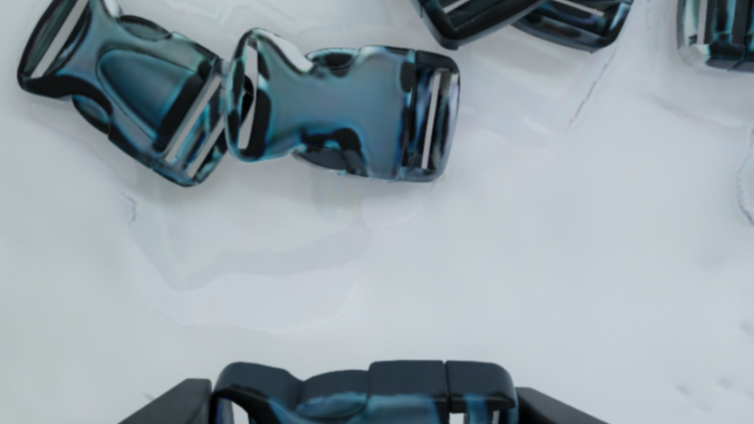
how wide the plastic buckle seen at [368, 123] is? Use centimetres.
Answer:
2.5 centimetres
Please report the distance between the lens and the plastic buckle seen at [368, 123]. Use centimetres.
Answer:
13.6 centimetres
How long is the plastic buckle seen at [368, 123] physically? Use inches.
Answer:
1.9 inches
